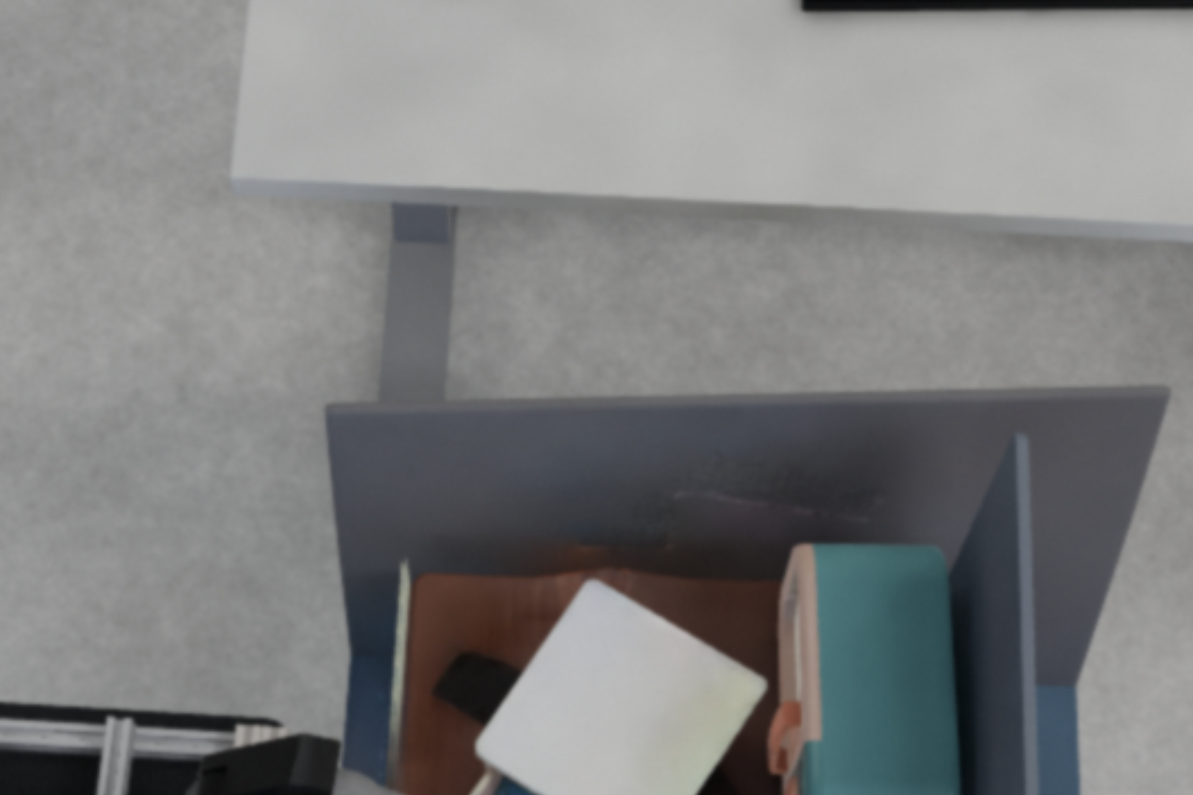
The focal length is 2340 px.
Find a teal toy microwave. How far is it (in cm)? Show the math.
Position in the image: (872, 682)
Edge pixels: (778, 710), (954, 710)
Apparent size = 954 - 778 = 176 px
Actual size: about 12.0 cm
Depth = focal length * actual size / apparent size = 2340 * 12.0 / 176 = 159.5 cm
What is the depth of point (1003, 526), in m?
1.544
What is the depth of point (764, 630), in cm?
177.2
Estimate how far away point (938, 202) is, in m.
1.834
